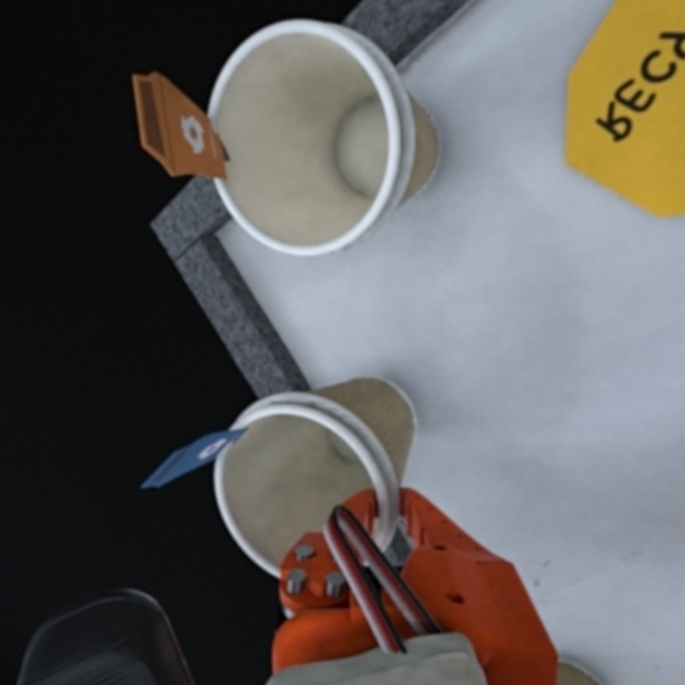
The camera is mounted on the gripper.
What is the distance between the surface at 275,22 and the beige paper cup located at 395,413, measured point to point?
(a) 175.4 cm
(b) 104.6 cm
b
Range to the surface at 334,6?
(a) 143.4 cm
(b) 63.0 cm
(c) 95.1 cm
c
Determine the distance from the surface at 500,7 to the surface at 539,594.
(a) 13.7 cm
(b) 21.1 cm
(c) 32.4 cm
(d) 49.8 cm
c
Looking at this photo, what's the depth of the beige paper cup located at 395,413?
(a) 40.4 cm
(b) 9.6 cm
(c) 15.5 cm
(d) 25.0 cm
d
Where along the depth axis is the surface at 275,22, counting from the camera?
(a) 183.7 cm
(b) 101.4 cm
b
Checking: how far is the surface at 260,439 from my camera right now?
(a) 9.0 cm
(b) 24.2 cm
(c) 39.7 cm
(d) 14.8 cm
b
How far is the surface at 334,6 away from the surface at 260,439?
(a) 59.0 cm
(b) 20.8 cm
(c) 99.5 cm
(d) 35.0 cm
c
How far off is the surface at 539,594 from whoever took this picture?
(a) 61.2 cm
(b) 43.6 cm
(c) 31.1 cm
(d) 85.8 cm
c
